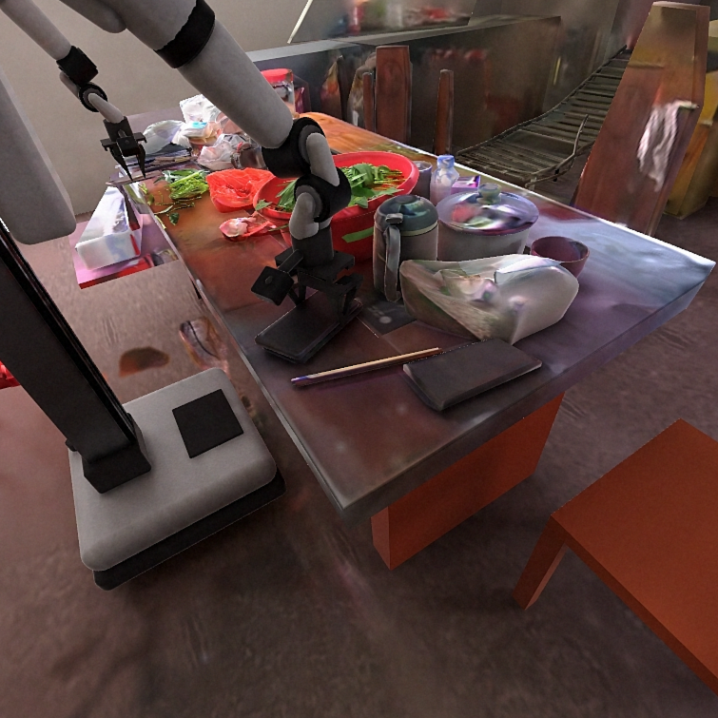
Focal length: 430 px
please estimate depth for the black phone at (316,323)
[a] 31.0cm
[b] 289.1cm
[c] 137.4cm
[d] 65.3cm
d
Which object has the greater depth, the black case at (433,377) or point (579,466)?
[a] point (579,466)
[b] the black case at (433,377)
a
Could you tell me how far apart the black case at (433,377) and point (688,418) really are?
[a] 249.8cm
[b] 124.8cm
b
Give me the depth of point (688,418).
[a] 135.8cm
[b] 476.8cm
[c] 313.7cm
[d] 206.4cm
a
